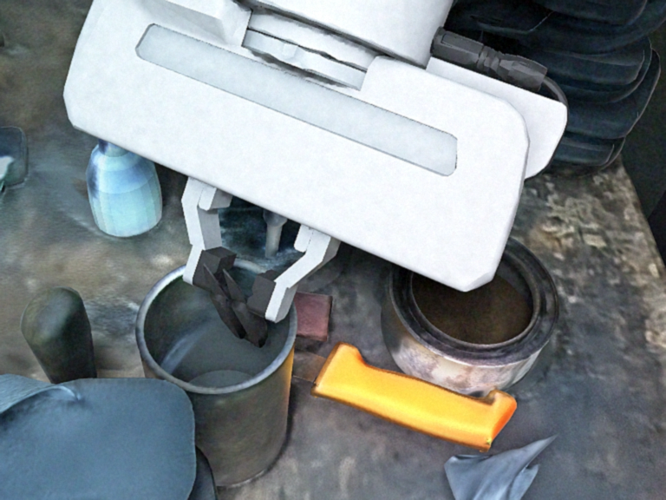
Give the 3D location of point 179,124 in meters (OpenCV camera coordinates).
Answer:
(-0.064, -0.052, 0.307)

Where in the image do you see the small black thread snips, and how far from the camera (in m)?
(238,322), 0.358 m

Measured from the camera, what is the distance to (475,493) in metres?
0.415

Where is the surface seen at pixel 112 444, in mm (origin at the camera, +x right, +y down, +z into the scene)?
(-91, 80, 304)

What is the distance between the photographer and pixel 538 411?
0.463 m

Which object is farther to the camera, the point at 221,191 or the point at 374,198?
the point at 221,191

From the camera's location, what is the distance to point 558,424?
45.9 cm

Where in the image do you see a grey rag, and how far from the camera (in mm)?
(517, 476), 428 mm

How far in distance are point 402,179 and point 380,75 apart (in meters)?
0.040

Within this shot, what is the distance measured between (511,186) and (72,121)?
0.190m

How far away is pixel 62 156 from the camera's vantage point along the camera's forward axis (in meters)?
0.568

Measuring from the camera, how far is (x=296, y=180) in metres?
0.296

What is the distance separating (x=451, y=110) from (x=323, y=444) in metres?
0.238

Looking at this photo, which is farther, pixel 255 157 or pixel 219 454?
pixel 219 454

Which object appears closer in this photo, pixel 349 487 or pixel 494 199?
pixel 494 199

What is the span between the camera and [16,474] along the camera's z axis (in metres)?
0.296

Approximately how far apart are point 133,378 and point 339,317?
0.196 m

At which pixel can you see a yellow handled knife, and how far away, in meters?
(454, 423), 0.434 meters

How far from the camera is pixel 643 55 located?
0.526 metres

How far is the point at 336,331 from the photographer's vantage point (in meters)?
0.488
